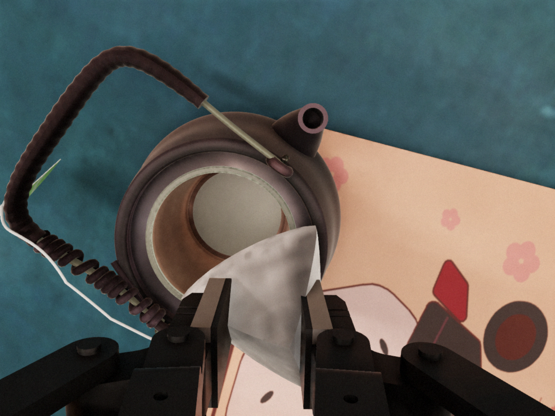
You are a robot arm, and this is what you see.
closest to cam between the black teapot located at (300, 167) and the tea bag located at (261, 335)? The tea bag.
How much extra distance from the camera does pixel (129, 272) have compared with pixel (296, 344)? Approximately 50mm.
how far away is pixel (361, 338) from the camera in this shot Approximately 114mm.
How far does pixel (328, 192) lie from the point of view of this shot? Approximately 202mm.
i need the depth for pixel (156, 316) Approximately 183mm.
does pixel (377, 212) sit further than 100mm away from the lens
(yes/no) Yes.
